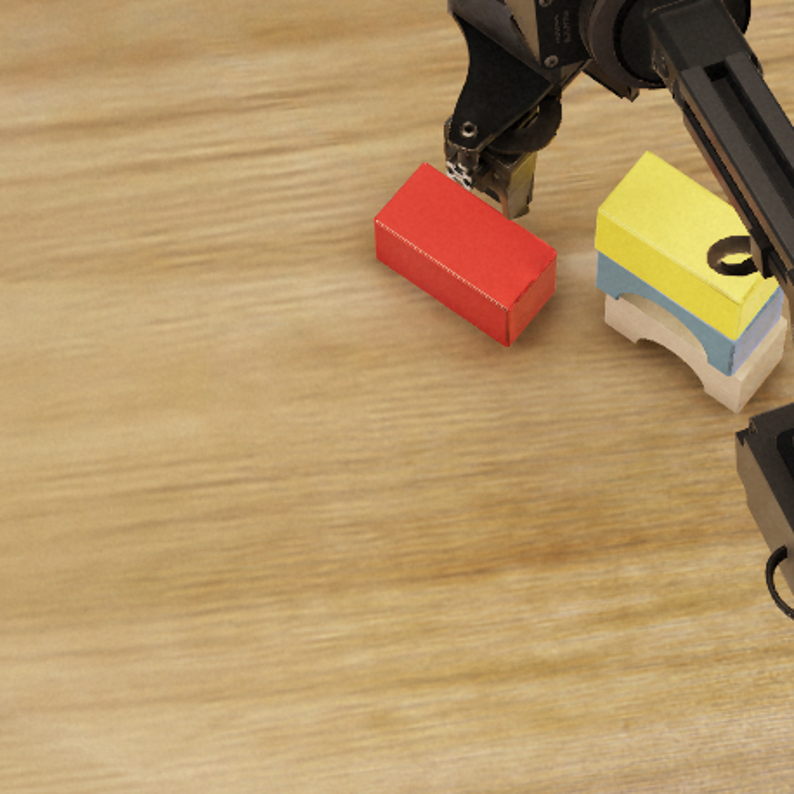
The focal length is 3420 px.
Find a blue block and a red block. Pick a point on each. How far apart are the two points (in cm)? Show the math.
Blue block: pixel (713, 340), depth ≈ 119.0 cm
Red block: pixel (475, 276), depth ≈ 121.7 cm
Difference in the image plane ≈ 8.7 cm
Depth difference = 121.7 - 119.0 = 2.7 cm
Straight-line distance = √(difference in the image plane² + depth difference²) = √(8.7² + 2.7²) = 9.1 cm
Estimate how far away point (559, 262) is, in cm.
125.7
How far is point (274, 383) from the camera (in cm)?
123.0
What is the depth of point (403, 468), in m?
1.217
